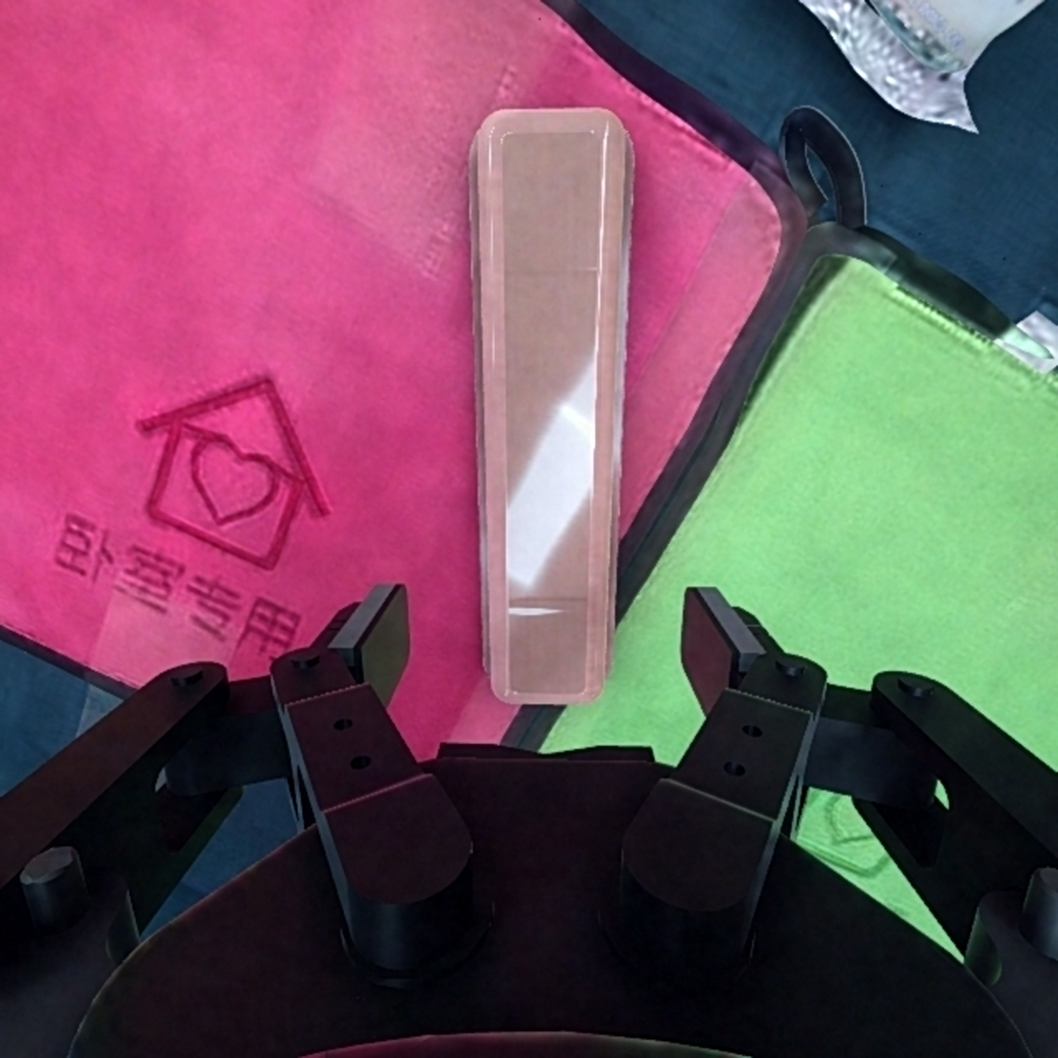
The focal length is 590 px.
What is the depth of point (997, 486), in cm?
21.8
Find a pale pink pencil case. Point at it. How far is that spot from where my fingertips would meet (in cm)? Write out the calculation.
Where the fingertips would meet: pixel (544, 619), depth ≈ 15.2 cm
Pale pink pencil case: pixel (552, 632), depth ≈ 21.0 cm
Forward = object depth - fingertip depth = 21.0 - 15.2 = 5.8 cm
Right of the fingertips ≈ 0.4 cm
Down from the fingertips ≈ 1.4 cm
Distance = √(forward² + right² + down²) = √(5.8² + 0.4² + 1.4²) = 6.0 cm
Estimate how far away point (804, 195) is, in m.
0.191
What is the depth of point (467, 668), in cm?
24.6
